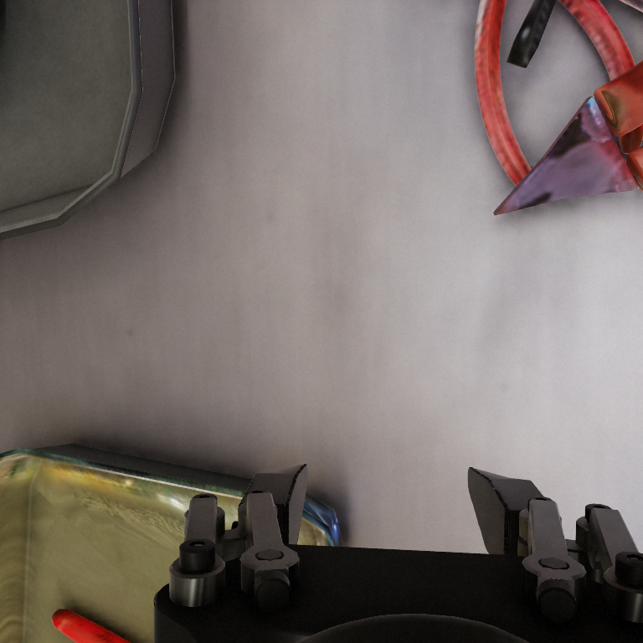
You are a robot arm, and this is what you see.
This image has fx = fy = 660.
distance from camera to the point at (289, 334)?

about 29.8 cm

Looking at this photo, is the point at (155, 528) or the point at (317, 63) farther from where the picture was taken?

the point at (155, 528)

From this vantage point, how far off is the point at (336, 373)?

about 29.3 cm

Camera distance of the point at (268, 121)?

about 28.9 cm

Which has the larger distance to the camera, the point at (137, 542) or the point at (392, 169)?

the point at (137, 542)

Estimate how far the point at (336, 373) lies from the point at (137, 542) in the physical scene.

about 14.0 cm

